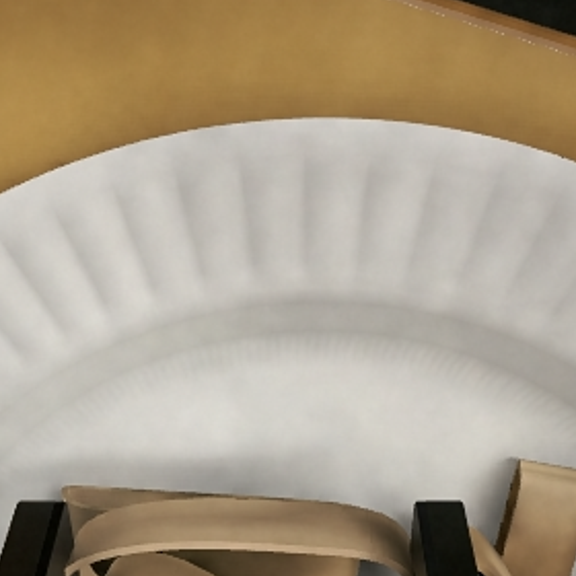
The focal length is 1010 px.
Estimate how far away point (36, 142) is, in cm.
16.4
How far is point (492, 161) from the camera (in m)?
0.149
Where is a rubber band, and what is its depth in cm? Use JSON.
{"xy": [535, 562], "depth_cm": 17.8}
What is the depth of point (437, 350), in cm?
17.1
